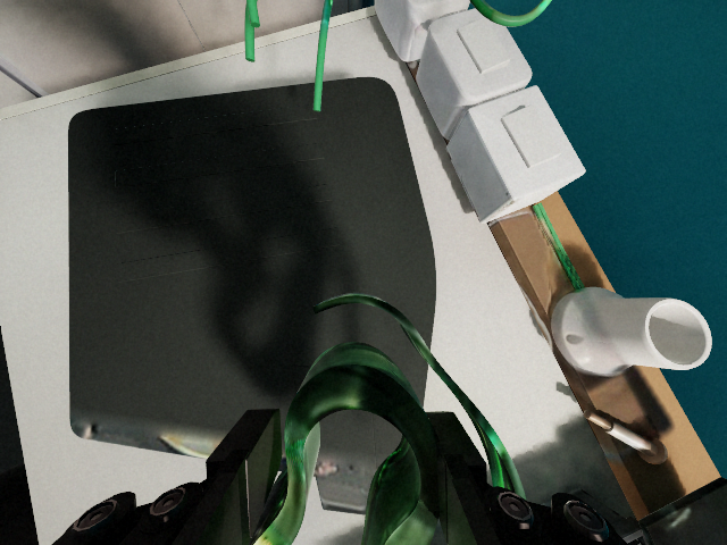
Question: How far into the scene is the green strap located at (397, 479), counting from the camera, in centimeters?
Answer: 6.4 cm

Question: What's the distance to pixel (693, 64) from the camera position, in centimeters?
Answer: 13.7 cm

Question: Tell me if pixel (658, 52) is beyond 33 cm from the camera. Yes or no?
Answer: no

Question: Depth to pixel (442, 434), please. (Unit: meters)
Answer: 0.056 m

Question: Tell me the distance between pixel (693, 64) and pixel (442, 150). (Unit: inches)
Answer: 5.7 in

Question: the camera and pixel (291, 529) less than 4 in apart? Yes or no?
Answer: yes

